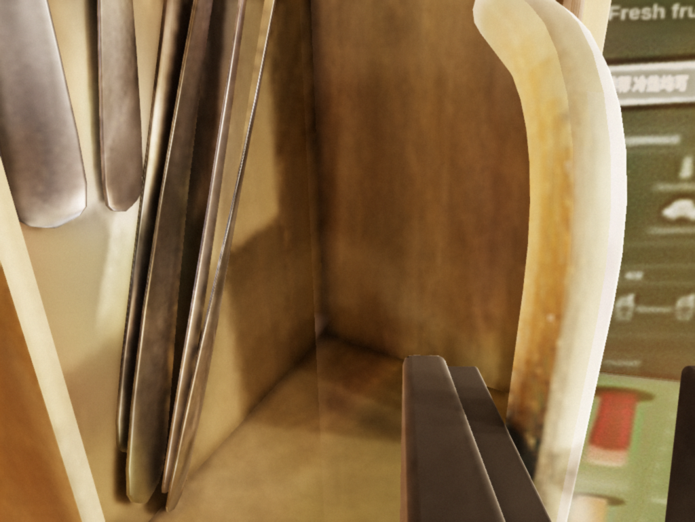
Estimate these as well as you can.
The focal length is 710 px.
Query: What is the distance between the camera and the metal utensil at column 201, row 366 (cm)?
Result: 27.8
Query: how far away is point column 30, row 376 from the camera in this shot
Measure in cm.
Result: 16.4
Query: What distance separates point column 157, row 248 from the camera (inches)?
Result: 9.9
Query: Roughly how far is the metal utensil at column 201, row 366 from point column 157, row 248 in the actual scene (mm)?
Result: 54
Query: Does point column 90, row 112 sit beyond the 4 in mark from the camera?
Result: yep
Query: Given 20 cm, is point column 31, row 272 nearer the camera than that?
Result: yep
